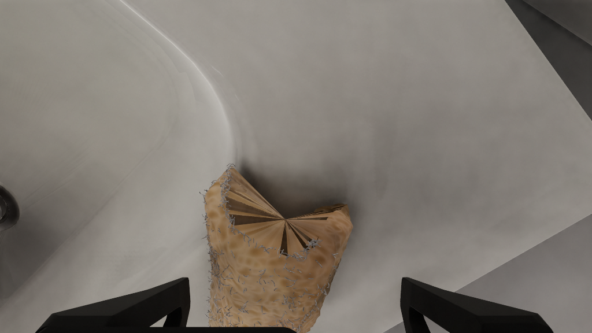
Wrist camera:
how far sideways is the spot at pixel (418, 225) from the tool tip
Reply in plain English. Answer: 6.1 cm right, approximately.
Tell me the distance from the viewpoint to the spot at pixel (117, 33). Reply in plain English. Answer: It's 27.8 cm away.
Give the lateral move that would center the gripper on the spot at pixel (117, 33). Reply in plain English. Answer: I'd say 10.8 cm left.
The spot at pixel (143, 124) — left of the gripper or not? Answer: Yep.
